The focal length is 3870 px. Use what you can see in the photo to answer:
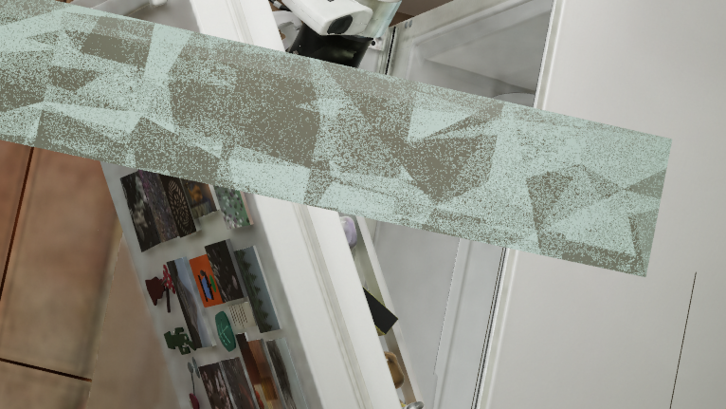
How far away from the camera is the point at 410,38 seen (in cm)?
462.7

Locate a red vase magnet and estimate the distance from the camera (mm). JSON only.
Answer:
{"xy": [156, 288], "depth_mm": 4437}

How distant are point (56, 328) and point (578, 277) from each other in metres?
1.641

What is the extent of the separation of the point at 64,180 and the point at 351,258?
5.203ft

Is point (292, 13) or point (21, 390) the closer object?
point (292, 13)

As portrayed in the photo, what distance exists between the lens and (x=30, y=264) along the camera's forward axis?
220.31 inches

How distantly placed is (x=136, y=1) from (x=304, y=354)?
42.8 cm

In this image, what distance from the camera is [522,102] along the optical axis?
464.4cm

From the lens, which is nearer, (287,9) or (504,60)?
(287,9)

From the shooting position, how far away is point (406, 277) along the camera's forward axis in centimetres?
458.2

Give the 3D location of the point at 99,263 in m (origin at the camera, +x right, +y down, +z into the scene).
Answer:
(-0.384, 0.085, 5.627)

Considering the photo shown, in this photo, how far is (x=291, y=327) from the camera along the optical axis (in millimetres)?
4021

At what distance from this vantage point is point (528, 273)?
160.99 inches

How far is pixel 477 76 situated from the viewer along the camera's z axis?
4.630 m

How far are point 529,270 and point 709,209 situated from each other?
8.57 inches

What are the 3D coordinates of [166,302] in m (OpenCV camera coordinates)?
(-0.225, 0.112, 4.435)

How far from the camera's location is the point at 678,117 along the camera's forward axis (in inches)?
163.70

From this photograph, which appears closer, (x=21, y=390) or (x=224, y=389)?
(x=224, y=389)
